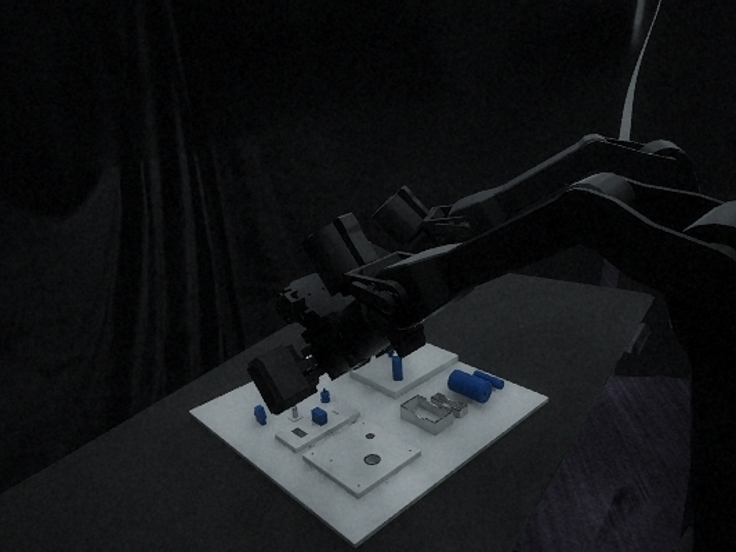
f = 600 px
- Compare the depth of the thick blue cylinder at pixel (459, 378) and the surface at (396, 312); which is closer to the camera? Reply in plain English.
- Comparing how far the thick blue cylinder at pixel (459, 378) and the surface at (396, 312) are from the camera, the nearer is the surface at (396, 312).
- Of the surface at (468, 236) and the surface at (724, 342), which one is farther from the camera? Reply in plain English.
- Between the surface at (724, 342) and the surface at (468, 236), the more distant from the lens is the surface at (468, 236).
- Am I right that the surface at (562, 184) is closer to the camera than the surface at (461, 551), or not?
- Nope.
